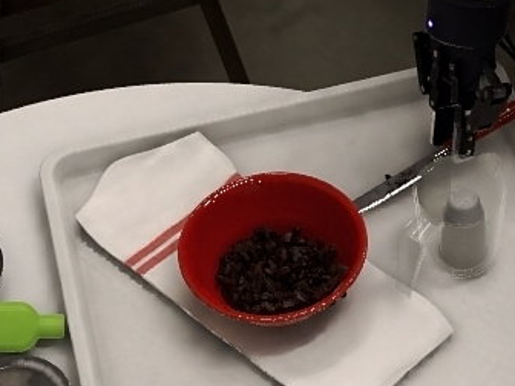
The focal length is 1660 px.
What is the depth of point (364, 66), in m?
2.690
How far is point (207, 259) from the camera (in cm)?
145.3
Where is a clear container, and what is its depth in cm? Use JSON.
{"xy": [449, 261], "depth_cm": 144.8}
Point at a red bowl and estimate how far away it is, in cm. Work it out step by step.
Location: (232, 202)
Edge pixels: (190, 289), (355, 206)
Span in the image = √((355 - 190)² + (289 - 206)²) = 185 px
Real span ≈ 16.2 cm
Depth = focal length × real span / span in the image = 1660 × 16.2 / 185 = 145.4 cm
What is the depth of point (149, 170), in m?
1.538
